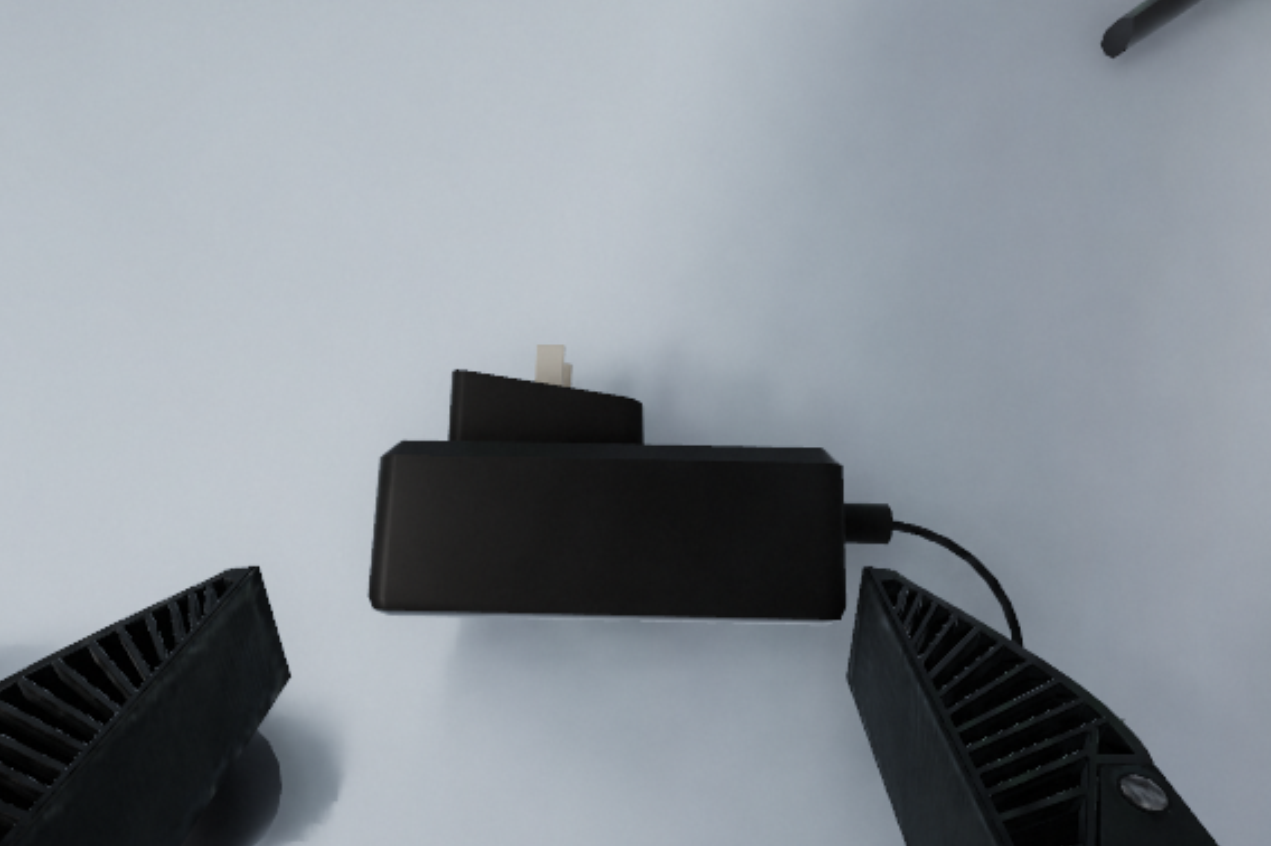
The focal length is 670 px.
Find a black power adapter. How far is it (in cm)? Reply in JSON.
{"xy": [741, 536], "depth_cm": 12.1}
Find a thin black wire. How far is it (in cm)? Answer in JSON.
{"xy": [945, 542], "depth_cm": 14.3}
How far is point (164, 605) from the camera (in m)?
0.110
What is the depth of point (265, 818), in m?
0.151
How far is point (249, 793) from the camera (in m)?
0.146
